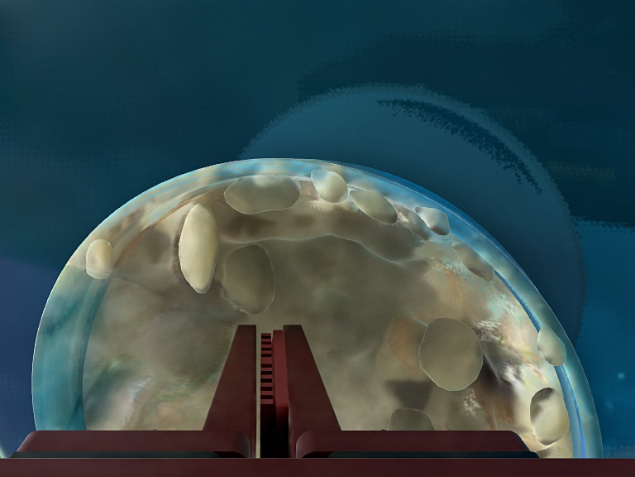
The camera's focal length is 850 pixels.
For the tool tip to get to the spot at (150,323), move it 2.6 centimeters to the left, 0.8 centimeters up and 1.4 centimeters forward.
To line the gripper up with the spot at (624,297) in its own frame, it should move 8.2 centimeters to the right and 1.2 centimeters up.
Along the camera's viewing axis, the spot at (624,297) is 19.4 centimeters out.
